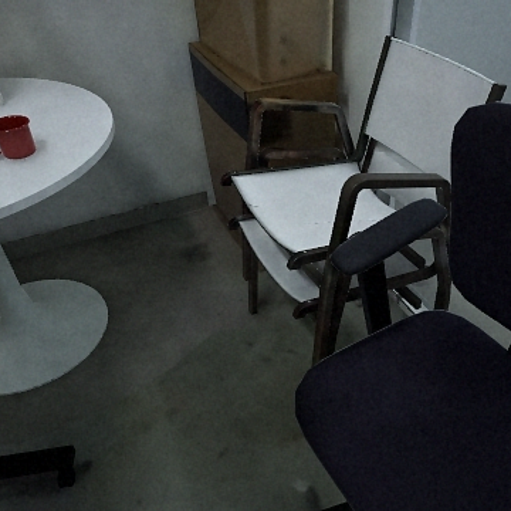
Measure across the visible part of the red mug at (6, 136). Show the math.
True span ≈ 10.9 cm
Edge pixels: (1, 117), (12, 158)
Apparent span = √((12 − 1)² + (158 − 117)²) = 42 px
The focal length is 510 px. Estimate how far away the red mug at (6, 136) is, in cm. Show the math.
Distance from the camera = focal length × true span ÷ apparent span = 510 × 10.9 ÷ 42 = 132.4 cm
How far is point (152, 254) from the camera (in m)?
2.149
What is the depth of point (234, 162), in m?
1.917
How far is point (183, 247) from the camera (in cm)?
218.8
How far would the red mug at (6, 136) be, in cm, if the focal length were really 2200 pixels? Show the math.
Distance from the camera = focal length × true span ÷ apparent span = 2200 × 10.9 ÷ 42 = 571.0 cm
